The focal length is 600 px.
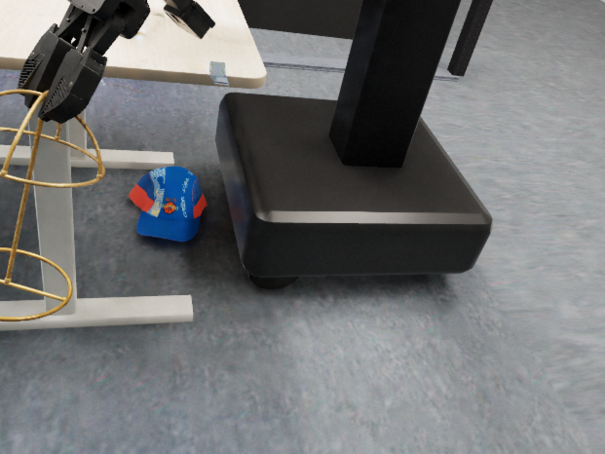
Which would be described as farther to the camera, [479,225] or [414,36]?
[479,225]

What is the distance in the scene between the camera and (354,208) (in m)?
1.32

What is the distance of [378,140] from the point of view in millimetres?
1424

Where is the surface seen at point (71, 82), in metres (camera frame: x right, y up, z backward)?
(-0.244, 0.153, -0.646)

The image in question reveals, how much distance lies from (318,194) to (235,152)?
24.4 cm

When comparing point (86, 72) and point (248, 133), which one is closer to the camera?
point (86, 72)

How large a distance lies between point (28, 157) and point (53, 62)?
3.348 ft

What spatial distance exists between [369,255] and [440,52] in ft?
1.56

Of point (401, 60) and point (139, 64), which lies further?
point (401, 60)

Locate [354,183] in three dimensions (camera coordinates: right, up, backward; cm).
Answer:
(12.1, 10.1, -139.8)

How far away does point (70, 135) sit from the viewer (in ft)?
5.24

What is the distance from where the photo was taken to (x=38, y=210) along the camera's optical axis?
1055mm

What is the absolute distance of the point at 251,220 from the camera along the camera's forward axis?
1259mm

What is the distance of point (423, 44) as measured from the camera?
4.209ft

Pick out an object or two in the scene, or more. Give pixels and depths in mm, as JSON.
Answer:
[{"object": "gold wire stand", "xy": [11, 151], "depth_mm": 631}]

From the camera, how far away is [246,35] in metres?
1.00

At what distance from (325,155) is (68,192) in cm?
63.5

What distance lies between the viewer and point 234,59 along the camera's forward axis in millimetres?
913
